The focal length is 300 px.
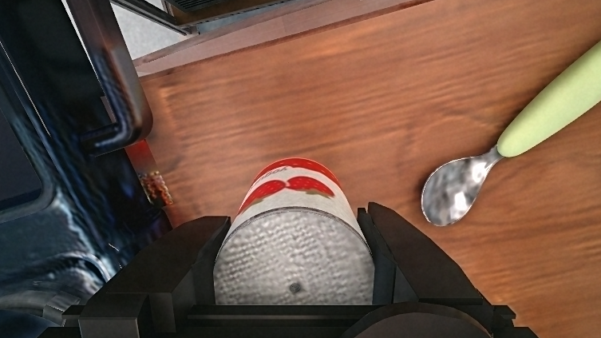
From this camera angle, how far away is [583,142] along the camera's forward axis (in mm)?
168

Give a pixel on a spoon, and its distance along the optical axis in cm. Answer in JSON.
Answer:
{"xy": [457, 192], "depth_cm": 17.3}

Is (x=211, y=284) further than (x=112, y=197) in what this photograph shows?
No

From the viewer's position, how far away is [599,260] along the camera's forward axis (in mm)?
187

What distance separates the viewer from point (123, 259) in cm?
13.9

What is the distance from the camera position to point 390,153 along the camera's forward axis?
0.554 feet

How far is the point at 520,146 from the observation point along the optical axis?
0.508 feet

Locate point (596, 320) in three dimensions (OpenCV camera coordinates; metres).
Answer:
(0.197, 0.100, 0.199)

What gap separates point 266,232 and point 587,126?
0.194 metres

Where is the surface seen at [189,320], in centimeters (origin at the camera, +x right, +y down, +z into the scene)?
(-2.5, 3.4, 6.6)

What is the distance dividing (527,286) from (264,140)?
191 millimetres

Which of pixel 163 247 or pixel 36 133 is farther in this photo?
pixel 36 133

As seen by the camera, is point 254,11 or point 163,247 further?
point 254,11

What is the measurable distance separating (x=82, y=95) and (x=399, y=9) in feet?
0.527

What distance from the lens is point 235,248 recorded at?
7.7 cm

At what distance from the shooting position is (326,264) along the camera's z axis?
7.8 cm

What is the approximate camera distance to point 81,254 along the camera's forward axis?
13.7 cm

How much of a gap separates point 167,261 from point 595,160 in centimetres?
22.5
